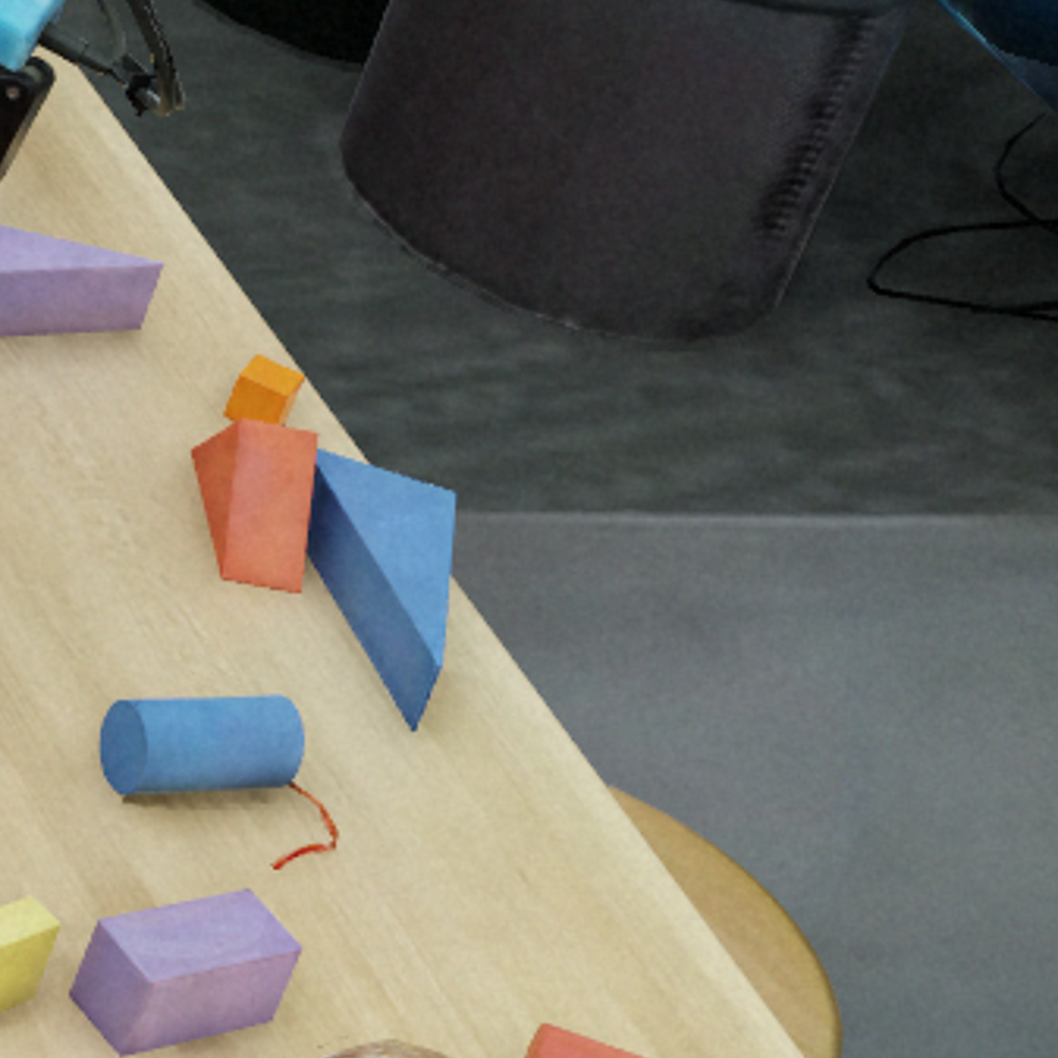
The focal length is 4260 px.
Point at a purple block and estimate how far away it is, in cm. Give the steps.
Pixel: (215, 940)
Opposite edges: (69, 997), (301, 945)
Span in the image = √((301 − 69)² + (997 − 945)²) = 238 px
Actual span ≈ 9.1 cm
Depth = focal length × actual span / span in the image = 4260 × 9.1 / 238 = 162.9 cm
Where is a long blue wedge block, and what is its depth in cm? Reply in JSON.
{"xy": [403, 544], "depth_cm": 189.6}
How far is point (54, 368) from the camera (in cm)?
201.0
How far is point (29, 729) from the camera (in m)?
1.757
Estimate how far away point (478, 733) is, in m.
1.857
